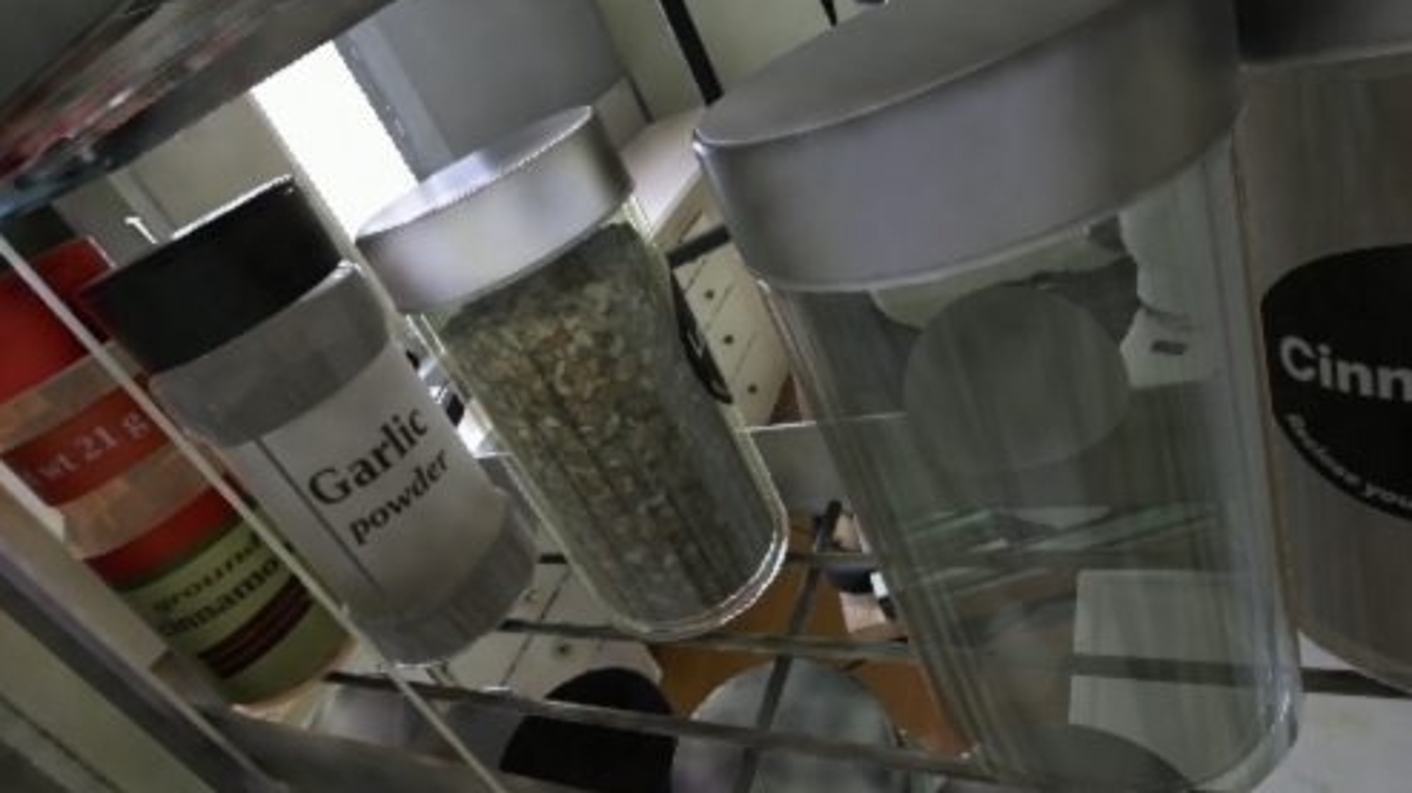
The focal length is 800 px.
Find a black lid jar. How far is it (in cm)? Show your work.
Pixel: (373, 482)
Endpoints: (283, 530), (449, 420)
Size in pixels = sqrt((449 - 283)**2 + (530 - 420)**2) = 199 px
Actual size ~ 4.0 cm
Distance from the camera = focal length * actual size / size in pixels = 800 * 4.0 / 199 = 16.1 cm
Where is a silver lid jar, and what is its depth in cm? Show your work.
Pixel: (660, 508)
Endpoints: (521, 494), (724, 383)
Size in pixels = sqrt((724 - 521)**2 + (494 - 383)**2) = 231 px
Actual size ~ 4.0 cm
Distance from the camera = focal length * actual size / size in pixels = 800 * 4.0 / 231 = 13.9 cm
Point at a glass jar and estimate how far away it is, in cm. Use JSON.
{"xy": [1041, 536], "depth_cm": 7.1}
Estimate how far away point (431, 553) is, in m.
0.166
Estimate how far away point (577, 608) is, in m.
1.932
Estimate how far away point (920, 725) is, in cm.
175.5
